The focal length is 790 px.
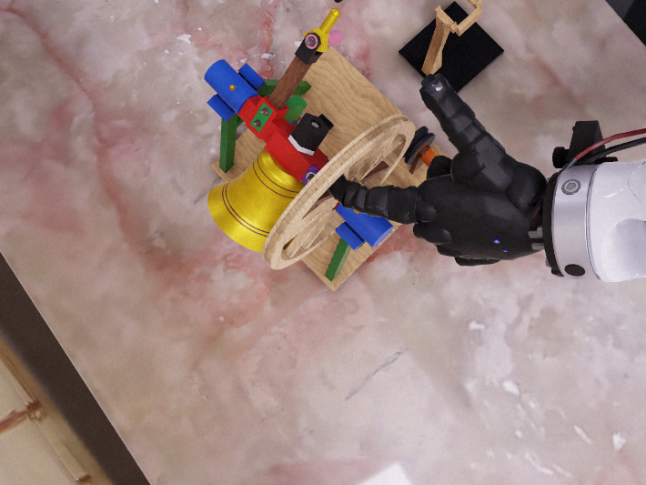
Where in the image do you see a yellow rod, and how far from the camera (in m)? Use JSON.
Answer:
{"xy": [324, 37], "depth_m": 0.653}

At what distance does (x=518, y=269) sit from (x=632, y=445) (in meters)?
0.202

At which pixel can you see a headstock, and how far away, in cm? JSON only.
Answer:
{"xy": [291, 157], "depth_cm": 69.0}

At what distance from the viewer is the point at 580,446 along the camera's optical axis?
77.7 cm

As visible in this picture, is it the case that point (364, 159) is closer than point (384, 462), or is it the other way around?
point (364, 159)

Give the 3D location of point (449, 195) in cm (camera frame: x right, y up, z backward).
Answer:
(9.2, 3.4, -57.4)

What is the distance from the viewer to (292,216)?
2.041 ft

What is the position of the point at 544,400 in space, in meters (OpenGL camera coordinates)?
(0.221, -0.158, -0.787)

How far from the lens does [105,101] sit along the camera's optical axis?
2.918ft

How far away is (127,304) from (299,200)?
0.326m

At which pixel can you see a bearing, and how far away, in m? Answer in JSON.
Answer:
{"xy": [224, 75], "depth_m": 0.706}

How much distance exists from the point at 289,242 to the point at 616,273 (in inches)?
12.47

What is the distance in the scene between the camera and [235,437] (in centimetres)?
82.6

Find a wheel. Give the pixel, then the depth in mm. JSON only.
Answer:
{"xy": [384, 156], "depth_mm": 700}

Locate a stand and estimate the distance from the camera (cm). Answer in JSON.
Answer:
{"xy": [452, 35], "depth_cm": 82.9}

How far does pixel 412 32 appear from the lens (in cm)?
84.8

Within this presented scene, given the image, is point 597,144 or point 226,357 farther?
point 226,357

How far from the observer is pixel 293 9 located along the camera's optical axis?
0.870 m

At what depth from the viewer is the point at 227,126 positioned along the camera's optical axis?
2.483 ft

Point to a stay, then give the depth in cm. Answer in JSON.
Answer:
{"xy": [302, 55], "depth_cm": 66.2}

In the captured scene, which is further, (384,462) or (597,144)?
(384,462)

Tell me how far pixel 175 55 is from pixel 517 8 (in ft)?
1.237

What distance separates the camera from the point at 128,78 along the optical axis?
888 mm
